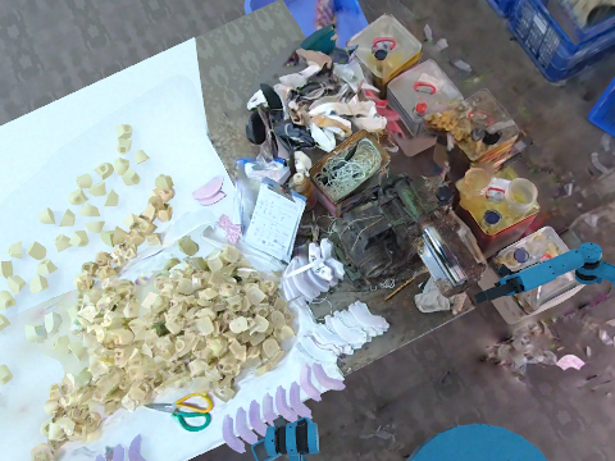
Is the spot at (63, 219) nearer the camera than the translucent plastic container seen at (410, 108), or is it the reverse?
spot at (63, 219)

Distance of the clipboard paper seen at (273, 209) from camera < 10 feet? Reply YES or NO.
YES

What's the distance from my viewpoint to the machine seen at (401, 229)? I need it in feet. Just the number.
5.4

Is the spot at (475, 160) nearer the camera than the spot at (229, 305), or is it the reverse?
spot at (229, 305)

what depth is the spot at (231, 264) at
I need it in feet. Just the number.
6.0

